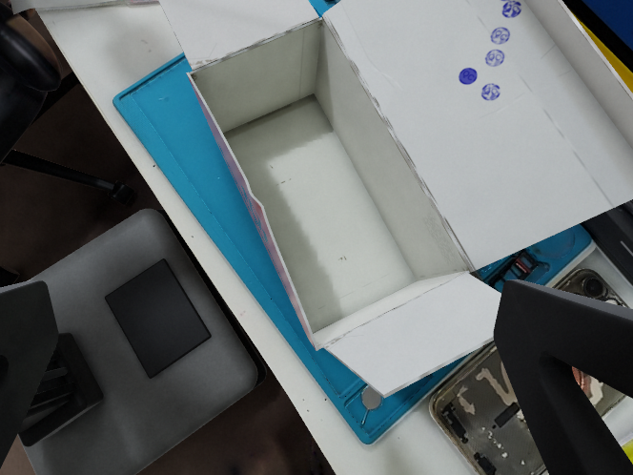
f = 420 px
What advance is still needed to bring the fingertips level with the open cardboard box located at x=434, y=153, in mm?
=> 152 mm ahead.
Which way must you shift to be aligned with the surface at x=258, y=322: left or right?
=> Should be left.
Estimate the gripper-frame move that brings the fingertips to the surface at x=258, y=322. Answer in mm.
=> The fingertips will meet the surface at x=258, y=322 after a gripper-frame move of 19 mm to the left, 145 mm down and 184 mm forward.
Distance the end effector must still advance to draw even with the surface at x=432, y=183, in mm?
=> Roughly 145 mm.
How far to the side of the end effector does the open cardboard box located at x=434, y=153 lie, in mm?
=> Just about 83 mm to the right.
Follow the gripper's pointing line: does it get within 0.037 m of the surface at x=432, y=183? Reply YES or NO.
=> NO
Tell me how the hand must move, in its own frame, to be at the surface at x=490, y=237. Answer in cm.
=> Measured from the fingertips in the end effector's frame, the surface at x=490, y=237 lies 10.7 cm to the right, 4.5 cm down and 12.4 cm forward.
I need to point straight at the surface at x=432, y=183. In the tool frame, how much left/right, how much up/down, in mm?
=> Shift 81 mm to the right and 23 mm down.
